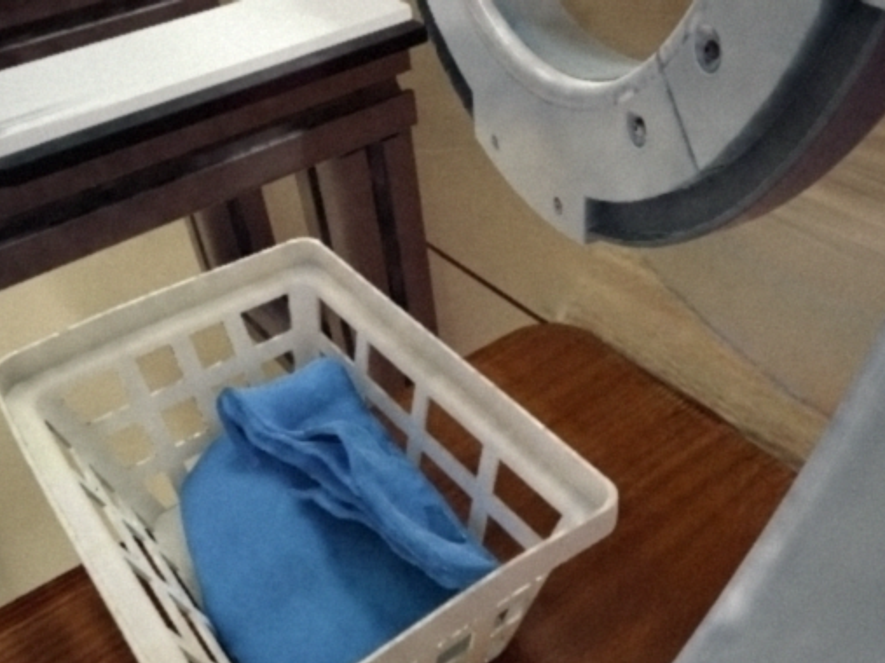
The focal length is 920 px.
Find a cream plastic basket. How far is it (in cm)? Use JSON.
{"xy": [142, 327], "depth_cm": 27.6}
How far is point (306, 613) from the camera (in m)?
0.243
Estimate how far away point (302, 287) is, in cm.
29.6
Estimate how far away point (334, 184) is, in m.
0.370
